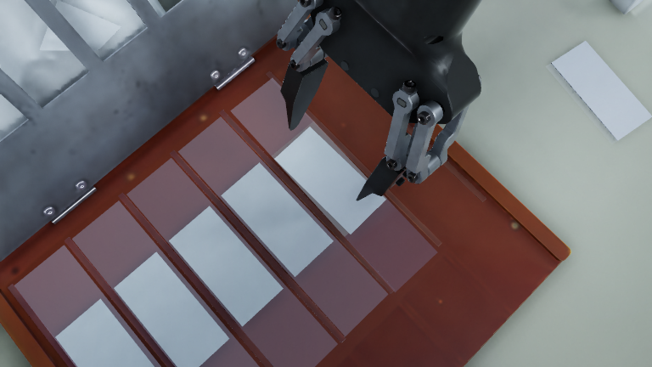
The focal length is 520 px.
[request] camera to the white strip at 306,155 distance pls
[reply] Around 367 millimeters
[request] how far away is the slotted board at 37,187 from the white strip at 306,155
[reply] Around 175 millimeters
[request] How far away does the translucent plastic film at 396,234 sit from the point where this was shot?
[reply] Around 354 millimeters
